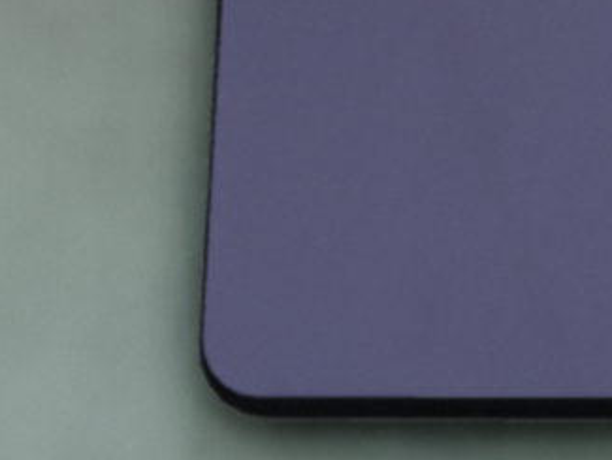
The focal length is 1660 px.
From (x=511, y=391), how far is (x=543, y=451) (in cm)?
1.2

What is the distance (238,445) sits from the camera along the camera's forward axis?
21.3cm

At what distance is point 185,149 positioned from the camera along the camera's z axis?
219 mm

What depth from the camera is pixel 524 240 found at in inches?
7.93

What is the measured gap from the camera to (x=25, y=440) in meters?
0.22

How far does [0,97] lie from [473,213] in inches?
2.64

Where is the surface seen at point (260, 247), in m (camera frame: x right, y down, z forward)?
(-0.006, 0.002, 0.207)

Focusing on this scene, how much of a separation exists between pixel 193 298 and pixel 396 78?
39mm

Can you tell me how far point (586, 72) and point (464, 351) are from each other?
3.7 cm

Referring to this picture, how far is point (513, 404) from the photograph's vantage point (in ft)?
0.65

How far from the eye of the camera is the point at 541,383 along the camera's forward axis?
0.20 m

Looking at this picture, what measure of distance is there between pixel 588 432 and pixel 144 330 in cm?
5.9

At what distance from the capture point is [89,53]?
8.79 inches

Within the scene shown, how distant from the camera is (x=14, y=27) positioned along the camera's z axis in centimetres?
22.6

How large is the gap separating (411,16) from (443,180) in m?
0.02

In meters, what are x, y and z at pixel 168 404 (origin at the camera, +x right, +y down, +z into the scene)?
(-0.018, 0.023, 0.215)

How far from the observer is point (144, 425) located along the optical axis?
0.21m

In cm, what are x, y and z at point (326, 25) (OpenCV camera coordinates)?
(0.3, -2.6, 20.9)
